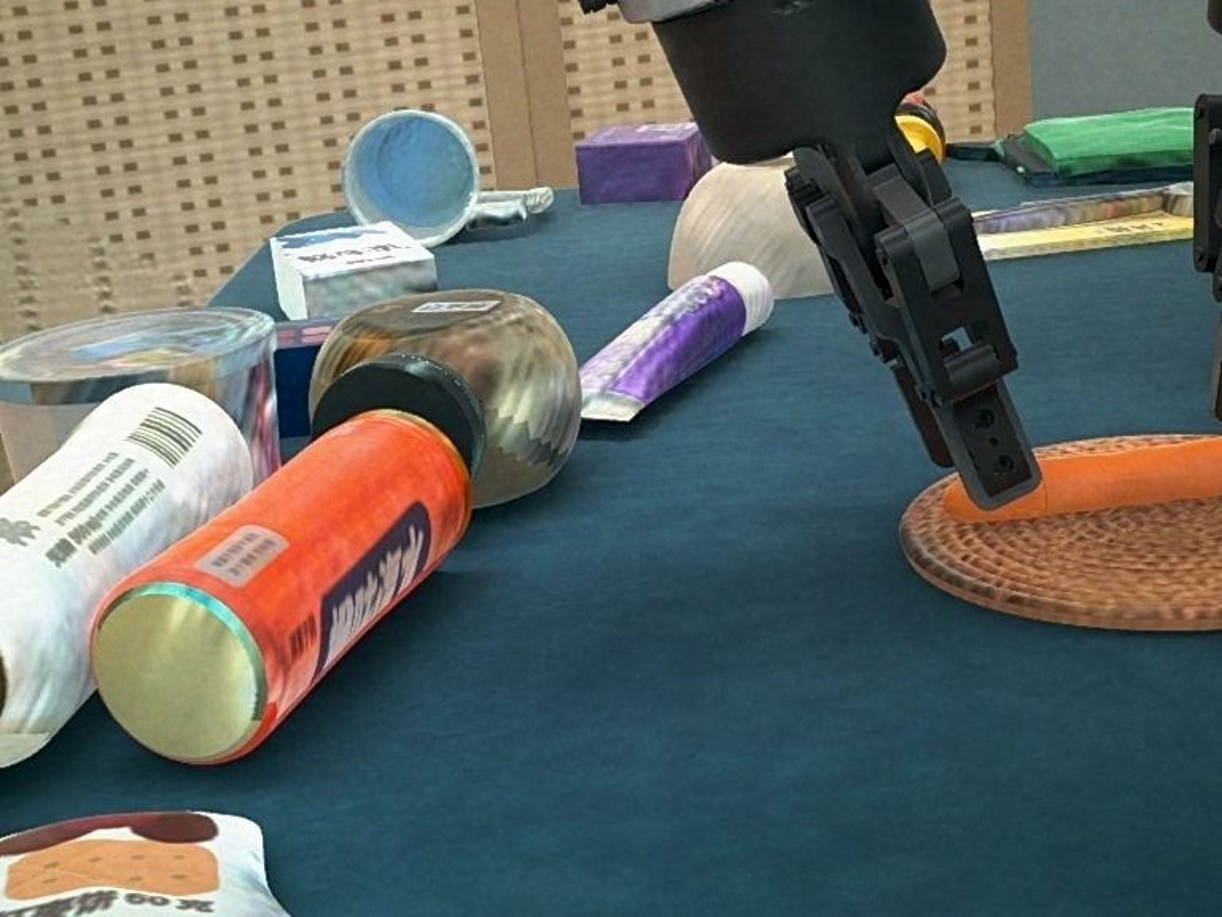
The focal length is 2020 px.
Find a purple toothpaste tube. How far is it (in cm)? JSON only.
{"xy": [669, 346], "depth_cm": 82.4}
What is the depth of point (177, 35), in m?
1.632
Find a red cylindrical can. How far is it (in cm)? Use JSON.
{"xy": [369, 491], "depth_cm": 59.0}
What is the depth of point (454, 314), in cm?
70.7
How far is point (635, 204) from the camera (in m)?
1.261
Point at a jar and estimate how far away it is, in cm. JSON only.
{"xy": [521, 456], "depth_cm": 69.5}
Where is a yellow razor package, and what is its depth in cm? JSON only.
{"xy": [1175, 204], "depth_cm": 103.4}
